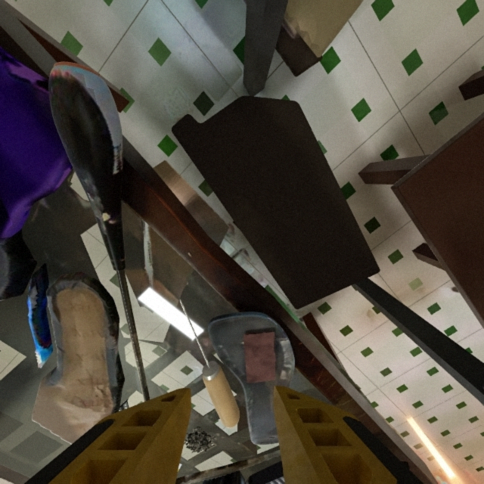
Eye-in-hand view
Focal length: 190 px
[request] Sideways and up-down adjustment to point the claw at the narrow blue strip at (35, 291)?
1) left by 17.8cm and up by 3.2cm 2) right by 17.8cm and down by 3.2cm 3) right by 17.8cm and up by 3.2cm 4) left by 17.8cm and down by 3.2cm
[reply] 1)
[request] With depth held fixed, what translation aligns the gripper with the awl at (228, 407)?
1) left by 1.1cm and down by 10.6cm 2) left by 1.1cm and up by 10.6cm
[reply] 1)
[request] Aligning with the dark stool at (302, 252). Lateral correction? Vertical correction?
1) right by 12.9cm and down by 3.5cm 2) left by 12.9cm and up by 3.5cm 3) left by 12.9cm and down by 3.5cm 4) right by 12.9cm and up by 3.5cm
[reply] 4)
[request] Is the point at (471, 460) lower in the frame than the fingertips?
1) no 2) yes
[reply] 2)
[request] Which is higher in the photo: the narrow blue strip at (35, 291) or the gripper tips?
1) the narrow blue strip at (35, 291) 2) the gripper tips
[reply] 1)
